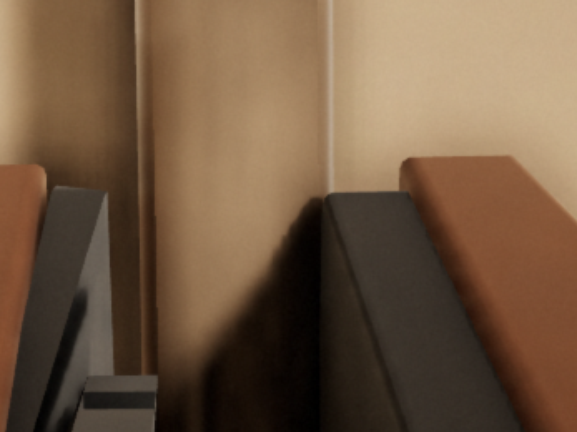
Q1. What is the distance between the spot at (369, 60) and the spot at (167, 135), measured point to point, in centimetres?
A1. 1.9 centimeters.

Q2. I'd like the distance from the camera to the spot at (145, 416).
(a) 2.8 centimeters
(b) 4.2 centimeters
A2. b

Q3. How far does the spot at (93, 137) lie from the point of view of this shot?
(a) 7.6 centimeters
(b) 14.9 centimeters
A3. a

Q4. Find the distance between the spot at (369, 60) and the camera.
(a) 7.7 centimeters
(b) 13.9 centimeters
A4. a

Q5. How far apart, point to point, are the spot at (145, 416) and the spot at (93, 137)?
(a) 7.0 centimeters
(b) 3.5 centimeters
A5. b

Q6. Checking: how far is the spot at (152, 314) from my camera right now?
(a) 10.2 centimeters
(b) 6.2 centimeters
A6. b

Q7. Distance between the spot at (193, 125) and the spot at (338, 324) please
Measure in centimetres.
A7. 0.9 centimeters.

